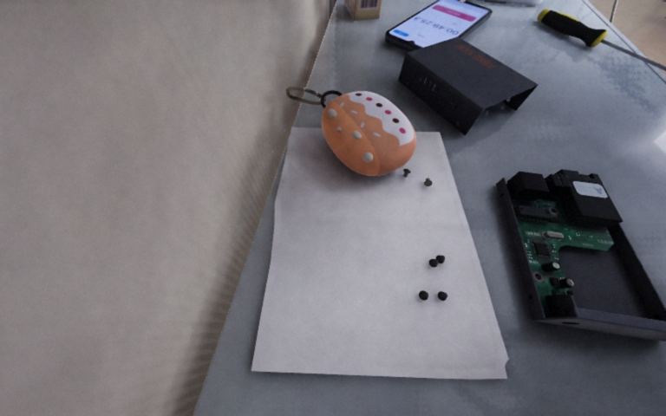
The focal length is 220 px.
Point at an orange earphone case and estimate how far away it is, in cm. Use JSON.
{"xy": [361, 141], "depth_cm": 14.4}
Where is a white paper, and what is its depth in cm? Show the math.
Pixel: (387, 222)
Endpoints: (272, 248), (477, 256)
Size in the image = sqrt((477 - 272)^2 + (256 - 248)^2) = 205 px
True size: about 13.0 cm
Distance from the camera = focal length * true size / size in the image = 220 * 13.0 / 205 = 14.0 cm
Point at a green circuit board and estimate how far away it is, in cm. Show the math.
Pixel: (547, 229)
Endpoints: (525, 250), (622, 221)
Size in the image = sqrt((622 - 525)^2 + (250 - 221)^2) = 101 px
True size: about 6.5 cm
Distance from the camera = focal length * true size / size in the image = 220 * 6.5 / 101 = 14.2 cm
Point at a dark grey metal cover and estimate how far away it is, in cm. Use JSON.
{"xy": [455, 73], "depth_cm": 19.5}
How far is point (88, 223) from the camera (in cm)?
6.5
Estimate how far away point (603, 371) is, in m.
0.112
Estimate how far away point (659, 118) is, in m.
0.212
